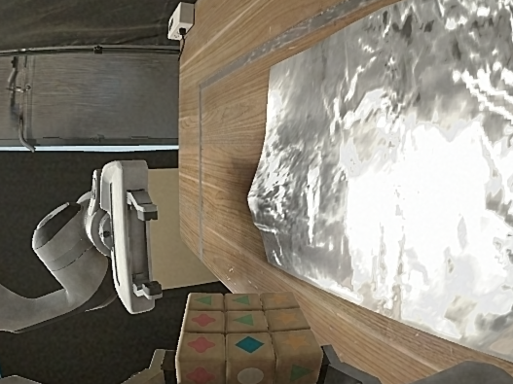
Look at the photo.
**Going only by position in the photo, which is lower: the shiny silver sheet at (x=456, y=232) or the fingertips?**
the fingertips

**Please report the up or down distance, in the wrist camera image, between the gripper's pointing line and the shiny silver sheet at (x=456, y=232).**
up: 4 cm

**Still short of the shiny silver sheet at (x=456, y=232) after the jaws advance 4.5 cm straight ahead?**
yes

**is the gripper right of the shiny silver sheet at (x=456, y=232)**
no

